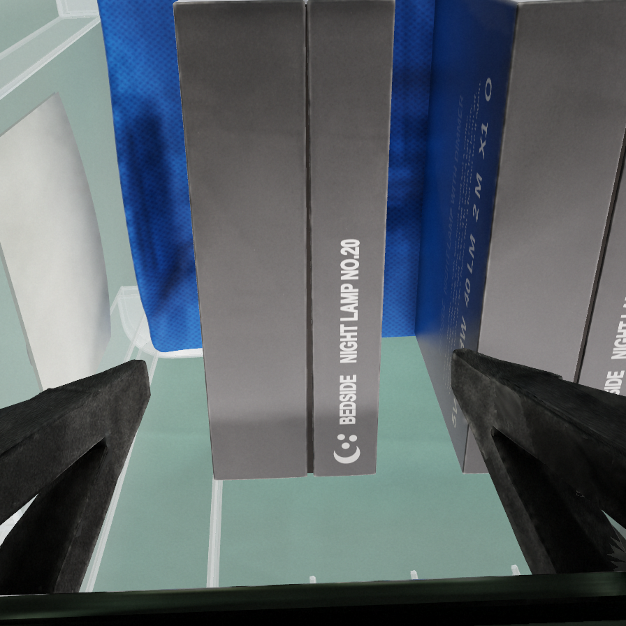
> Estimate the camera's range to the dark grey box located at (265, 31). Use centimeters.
About 15.6 centimeters.
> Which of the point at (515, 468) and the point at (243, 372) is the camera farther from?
Looks like the point at (243, 372).
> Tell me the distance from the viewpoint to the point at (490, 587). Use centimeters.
The point at (490, 587) sits about 8.6 centimeters away.
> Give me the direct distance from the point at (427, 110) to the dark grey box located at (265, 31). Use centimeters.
Approximately 10.8 centimeters.
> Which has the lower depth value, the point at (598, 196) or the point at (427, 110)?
The closer one is the point at (598, 196).
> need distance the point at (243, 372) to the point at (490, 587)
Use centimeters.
About 12.2 centimeters, straight-line.
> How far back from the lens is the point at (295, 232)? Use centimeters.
Roughly 18.0 centimeters from the viewpoint.
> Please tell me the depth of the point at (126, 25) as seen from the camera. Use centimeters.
23.4 centimeters, roughly.
